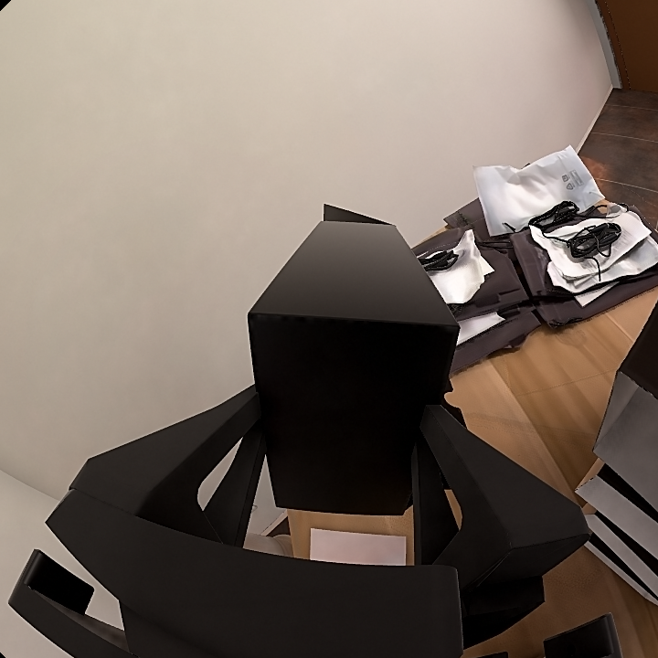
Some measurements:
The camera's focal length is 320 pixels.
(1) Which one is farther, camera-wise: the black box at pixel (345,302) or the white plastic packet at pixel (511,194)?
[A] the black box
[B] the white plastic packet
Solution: [B] the white plastic packet
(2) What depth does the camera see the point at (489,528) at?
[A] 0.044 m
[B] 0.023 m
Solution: [A] 0.044 m
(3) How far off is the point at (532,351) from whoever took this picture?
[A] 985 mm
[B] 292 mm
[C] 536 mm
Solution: [B] 292 mm
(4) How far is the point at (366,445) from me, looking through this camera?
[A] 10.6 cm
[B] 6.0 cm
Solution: [A] 10.6 cm
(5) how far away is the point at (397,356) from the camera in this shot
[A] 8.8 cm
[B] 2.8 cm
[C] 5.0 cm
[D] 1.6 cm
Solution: [A] 8.8 cm
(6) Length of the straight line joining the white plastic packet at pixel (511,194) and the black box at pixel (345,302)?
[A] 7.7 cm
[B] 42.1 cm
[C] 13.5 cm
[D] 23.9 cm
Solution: [B] 42.1 cm
